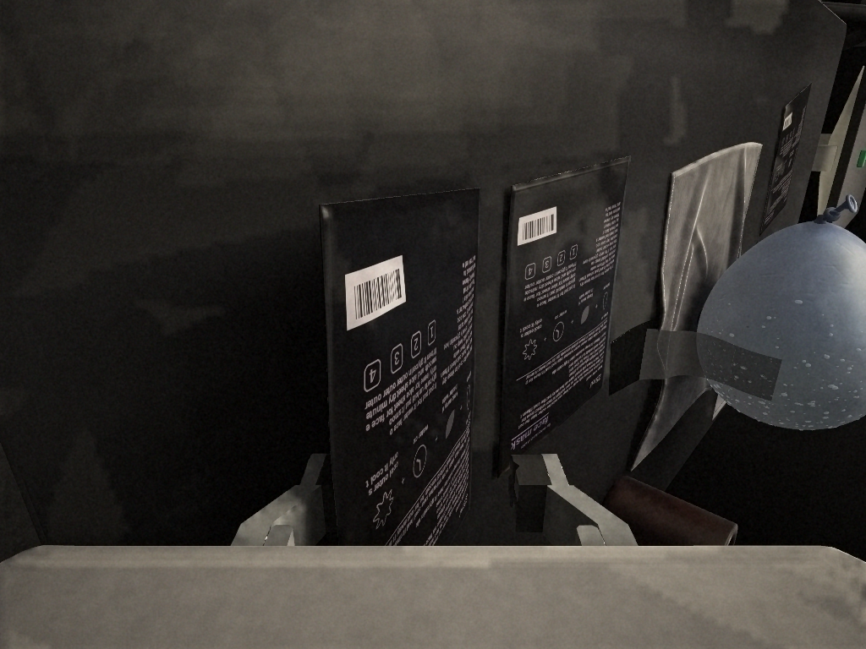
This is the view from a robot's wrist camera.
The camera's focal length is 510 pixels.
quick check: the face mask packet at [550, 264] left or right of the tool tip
right

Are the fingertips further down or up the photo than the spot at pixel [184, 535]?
up

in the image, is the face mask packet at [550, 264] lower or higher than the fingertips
higher

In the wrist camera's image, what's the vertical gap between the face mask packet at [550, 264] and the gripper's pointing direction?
up by 2.9 centimetres

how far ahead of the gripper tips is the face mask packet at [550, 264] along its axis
14.4 centimetres

